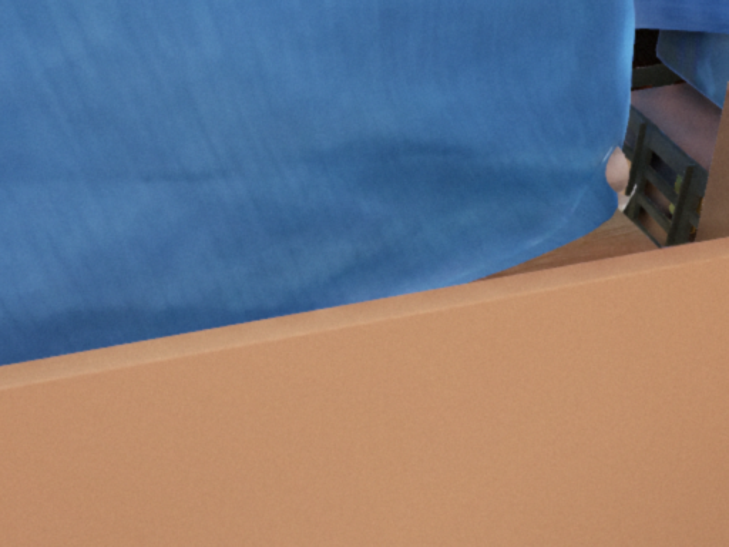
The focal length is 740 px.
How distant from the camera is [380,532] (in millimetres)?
198

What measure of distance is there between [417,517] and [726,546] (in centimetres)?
11.0

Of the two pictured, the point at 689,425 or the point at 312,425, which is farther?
the point at 689,425

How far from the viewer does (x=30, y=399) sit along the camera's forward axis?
0.152 m

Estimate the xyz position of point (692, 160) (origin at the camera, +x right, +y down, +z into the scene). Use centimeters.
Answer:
(16.8, -5.8, 38.0)

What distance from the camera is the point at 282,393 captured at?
16.5 centimetres

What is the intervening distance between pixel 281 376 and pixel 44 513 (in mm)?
64

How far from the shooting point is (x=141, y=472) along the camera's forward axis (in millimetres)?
169

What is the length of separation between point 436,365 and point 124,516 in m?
0.082

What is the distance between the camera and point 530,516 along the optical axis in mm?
207

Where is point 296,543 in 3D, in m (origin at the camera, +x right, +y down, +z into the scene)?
(-0.018, 0.070, 0.194)

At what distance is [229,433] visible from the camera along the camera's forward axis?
0.168 metres

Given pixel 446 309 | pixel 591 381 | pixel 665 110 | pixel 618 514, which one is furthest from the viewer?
pixel 665 110

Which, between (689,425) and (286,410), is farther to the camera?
(689,425)

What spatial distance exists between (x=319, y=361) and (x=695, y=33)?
363 mm

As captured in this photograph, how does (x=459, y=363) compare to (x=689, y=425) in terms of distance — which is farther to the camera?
(x=689, y=425)

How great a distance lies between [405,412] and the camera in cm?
17.6

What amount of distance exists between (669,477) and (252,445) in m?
0.120

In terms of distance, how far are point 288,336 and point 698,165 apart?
0.967ft

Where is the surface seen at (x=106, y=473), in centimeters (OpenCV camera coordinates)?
(-5.8, 4.5, 16.7)

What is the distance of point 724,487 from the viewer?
0.717ft

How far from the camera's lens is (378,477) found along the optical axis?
18.6cm

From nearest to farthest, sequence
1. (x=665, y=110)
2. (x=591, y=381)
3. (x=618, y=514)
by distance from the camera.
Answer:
1. (x=591, y=381)
2. (x=618, y=514)
3. (x=665, y=110)
